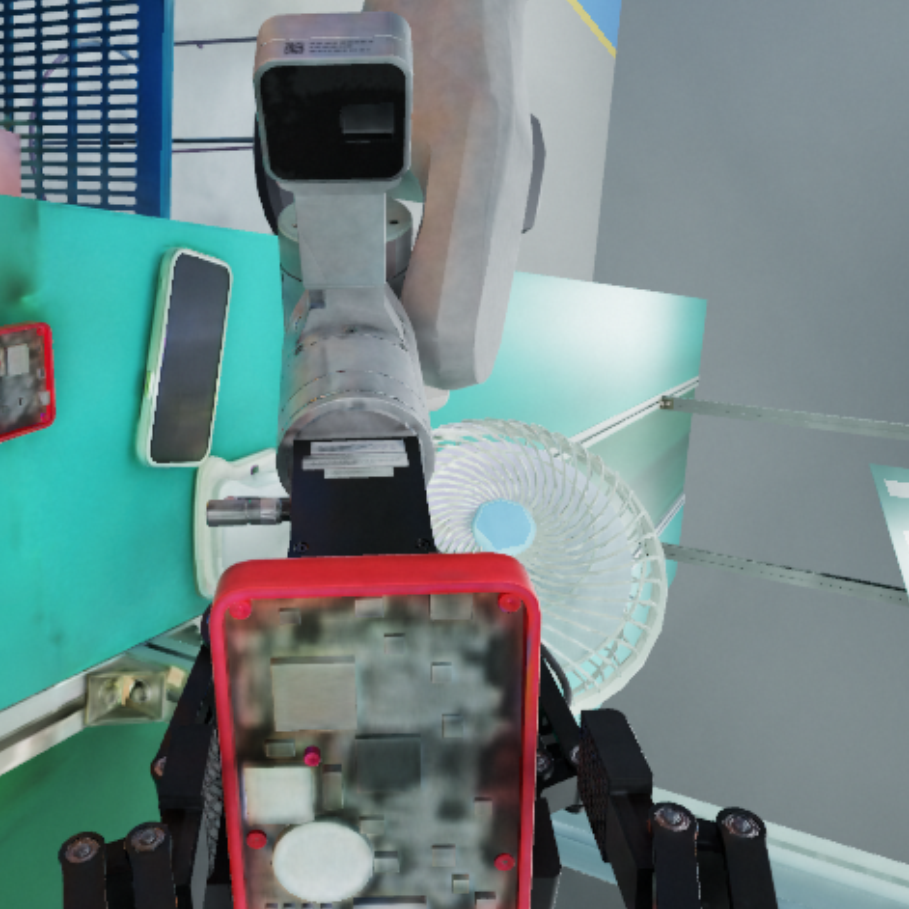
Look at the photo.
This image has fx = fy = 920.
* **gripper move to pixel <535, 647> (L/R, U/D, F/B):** 2.6 cm right, 2.0 cm up, 0.8 cm forward
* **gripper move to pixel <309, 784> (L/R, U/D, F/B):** 1.7 cm left, 1.3 cm down, 1.0 cm forward
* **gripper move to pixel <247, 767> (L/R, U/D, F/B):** 2.9 cm left, 1.0 cm down, 1.1 cm forward
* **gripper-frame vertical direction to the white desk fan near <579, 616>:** down
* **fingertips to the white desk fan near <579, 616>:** 42.4 cm
